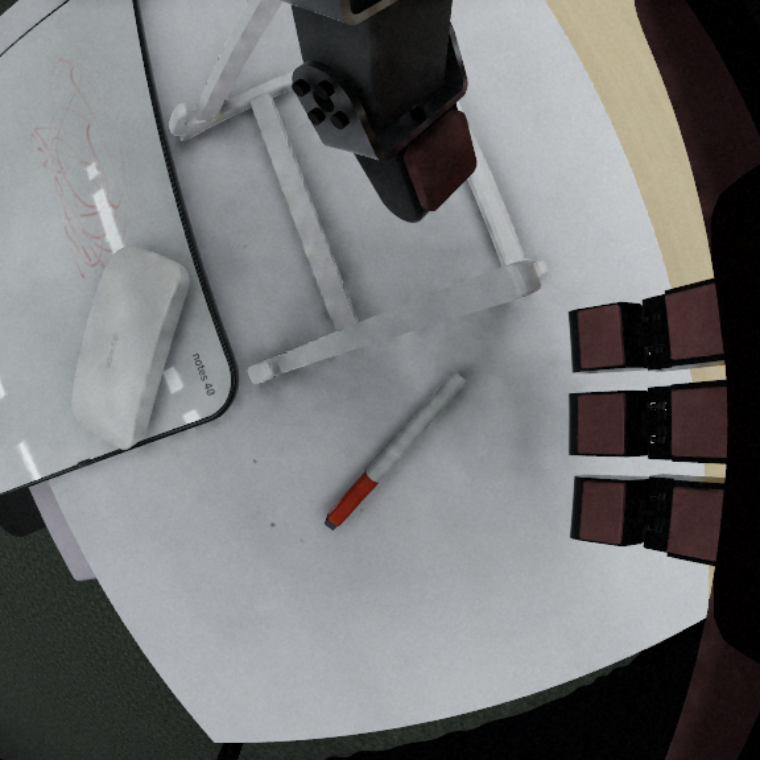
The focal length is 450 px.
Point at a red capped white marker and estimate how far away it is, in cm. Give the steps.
Location: (418, 425)
Opposite edges: (370, 478), (460, 376)
Span in the image = √((460 − 370)² + (478 − 376)²) = 136 px
Physical span ≈ 8.1 cm
Depth = focal length × physical span / span in the image = 450 × 8.1 / 136 = 26.8 cm
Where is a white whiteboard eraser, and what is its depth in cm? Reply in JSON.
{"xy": [137, 277], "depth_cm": 23.3}
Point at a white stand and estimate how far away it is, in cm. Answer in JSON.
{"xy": [512, 283], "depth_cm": 11.9}
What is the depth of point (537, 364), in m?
0.26
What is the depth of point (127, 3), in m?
0.23
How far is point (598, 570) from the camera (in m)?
0.28
